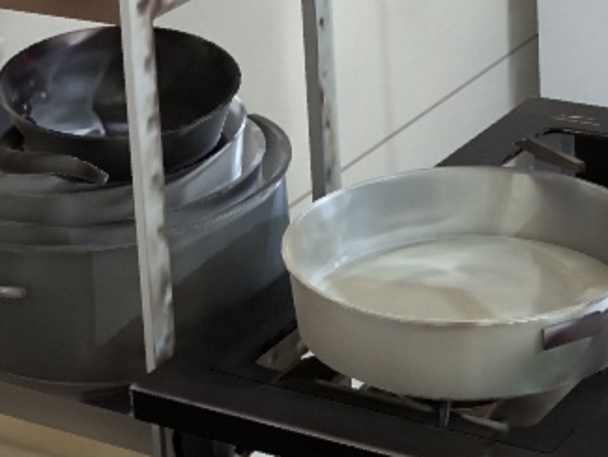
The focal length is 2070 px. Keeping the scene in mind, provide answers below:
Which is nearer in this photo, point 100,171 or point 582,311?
point 582,311

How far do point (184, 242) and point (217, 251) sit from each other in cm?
3.7

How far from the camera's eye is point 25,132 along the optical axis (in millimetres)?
1808

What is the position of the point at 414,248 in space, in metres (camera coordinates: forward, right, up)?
(1.820, 0.097, -0.017)

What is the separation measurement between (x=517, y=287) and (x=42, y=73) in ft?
1.64

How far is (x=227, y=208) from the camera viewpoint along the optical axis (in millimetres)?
1785

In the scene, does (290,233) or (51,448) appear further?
(51,448)

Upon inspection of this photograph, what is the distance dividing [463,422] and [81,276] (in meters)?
0.37

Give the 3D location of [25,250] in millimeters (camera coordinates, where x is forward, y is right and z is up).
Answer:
(1752, -236, -18)

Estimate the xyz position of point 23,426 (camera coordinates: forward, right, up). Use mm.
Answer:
(2241, -303, -213)

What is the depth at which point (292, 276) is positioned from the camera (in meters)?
1.65

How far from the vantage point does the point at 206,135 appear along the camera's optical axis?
5.978ft

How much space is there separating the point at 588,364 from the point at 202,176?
0.39 m

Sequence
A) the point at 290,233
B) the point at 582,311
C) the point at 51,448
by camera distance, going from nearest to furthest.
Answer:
the point at 582,311
the point at 290,233
the point at 51,448

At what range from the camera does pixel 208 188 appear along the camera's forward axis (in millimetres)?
1806

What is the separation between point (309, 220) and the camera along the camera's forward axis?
1756 millimetres

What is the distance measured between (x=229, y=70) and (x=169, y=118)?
0.267 ft

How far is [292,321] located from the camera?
1.78 m

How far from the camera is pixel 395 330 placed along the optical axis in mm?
1575

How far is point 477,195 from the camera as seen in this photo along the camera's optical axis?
1828mm

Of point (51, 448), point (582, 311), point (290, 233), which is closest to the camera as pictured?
point (582, 311)

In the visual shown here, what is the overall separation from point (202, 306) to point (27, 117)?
23.2 cm

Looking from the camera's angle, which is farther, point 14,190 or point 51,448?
point 51,448
